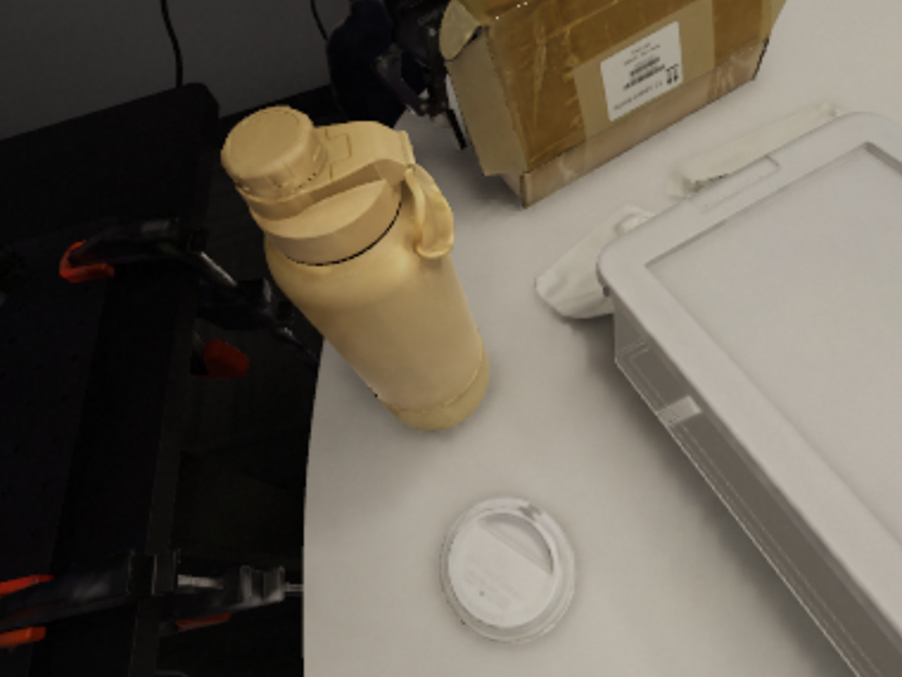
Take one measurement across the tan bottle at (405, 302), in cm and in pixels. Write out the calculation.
Real size ≈ 8.0 cm
Edge pixels: (334, 347), (455, 271)
Apparent size = √((455 - 334)² + (347 - 271)²) = 143 px
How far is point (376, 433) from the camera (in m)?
0.422
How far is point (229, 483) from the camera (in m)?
0.549
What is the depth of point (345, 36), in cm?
126.9
